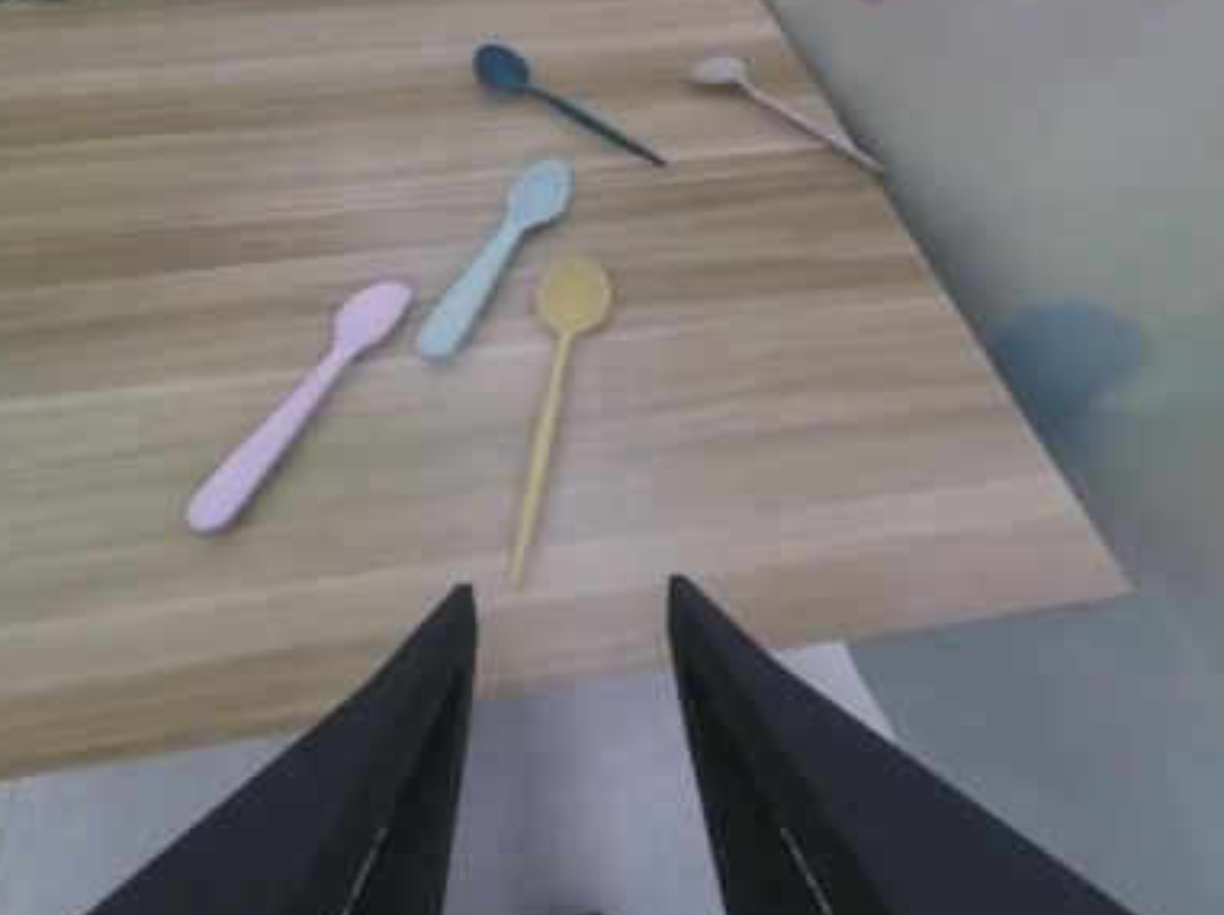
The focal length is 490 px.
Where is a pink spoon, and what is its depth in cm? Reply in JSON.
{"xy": [245, 463], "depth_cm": 22.9}
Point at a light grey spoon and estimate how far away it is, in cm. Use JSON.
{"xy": [708, 75], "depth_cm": 37.4}
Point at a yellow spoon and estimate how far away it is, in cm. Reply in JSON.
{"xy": [570, 306], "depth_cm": 28.0}
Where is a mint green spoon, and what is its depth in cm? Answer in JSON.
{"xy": [444, 332], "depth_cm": 26.3}
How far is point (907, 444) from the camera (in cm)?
24.4
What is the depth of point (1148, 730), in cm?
22.5
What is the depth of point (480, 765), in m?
0.780
